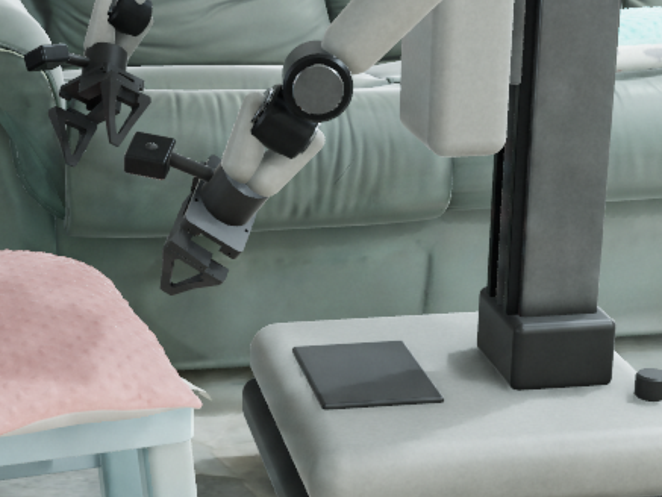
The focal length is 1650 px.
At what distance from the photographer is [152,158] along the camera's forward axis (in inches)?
61.51

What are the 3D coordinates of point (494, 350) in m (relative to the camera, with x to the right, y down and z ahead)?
(0.205, 0.129, 2.102)

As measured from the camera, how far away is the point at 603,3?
1.945 m

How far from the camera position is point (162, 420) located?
175.5 centimetres

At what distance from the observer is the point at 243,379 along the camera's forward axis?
2605 millimetres

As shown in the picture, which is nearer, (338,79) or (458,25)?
(338,79)

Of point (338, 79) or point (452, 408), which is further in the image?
point (452, 408)

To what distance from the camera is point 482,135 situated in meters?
1.925

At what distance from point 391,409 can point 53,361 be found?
476 mm

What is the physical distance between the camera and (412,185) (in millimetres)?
2463

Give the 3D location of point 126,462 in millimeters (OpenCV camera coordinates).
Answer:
(-254, 267, 2038)

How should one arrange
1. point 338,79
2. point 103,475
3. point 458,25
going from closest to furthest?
point 338,79 < point 458,25 < point 103,475

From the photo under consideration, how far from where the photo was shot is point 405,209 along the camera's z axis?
97.79 inches

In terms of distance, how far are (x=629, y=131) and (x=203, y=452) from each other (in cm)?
80.6

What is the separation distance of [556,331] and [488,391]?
110mm

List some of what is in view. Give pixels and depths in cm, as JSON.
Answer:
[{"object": "pink pillow", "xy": [40, 347], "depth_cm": 169.0}]

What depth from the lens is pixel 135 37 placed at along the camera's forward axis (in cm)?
212.9

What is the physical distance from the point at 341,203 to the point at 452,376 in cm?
44.7
